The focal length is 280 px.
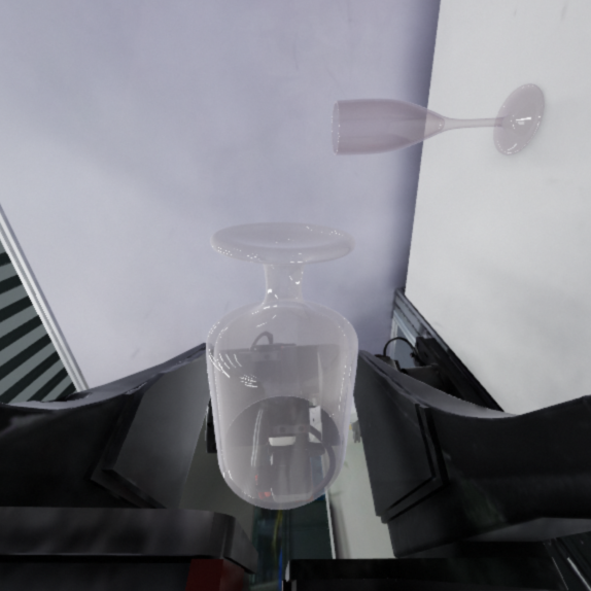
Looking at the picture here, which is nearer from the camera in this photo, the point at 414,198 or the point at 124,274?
the point at 414,198

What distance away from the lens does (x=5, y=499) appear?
0.153ft

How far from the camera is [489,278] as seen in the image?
0.370 m

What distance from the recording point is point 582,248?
0.245m

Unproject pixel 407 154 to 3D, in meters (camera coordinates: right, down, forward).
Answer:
(0.243, -0.307, 0.578)

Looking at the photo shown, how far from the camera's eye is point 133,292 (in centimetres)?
71.2

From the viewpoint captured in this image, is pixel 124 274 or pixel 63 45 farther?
pixel 124 274

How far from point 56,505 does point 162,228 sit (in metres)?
0.668

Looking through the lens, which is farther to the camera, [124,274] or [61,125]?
[124,274]

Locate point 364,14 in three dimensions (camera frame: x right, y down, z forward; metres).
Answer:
(0.126, -0.509, 0.472)

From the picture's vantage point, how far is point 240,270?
0.691 metres

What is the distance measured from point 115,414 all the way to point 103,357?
2.919 ft

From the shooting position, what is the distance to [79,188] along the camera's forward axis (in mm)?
599

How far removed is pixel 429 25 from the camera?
1.571ft

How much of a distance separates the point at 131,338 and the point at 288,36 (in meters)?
0.786

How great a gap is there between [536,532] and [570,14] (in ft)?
1.337

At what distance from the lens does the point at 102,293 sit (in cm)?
71.2
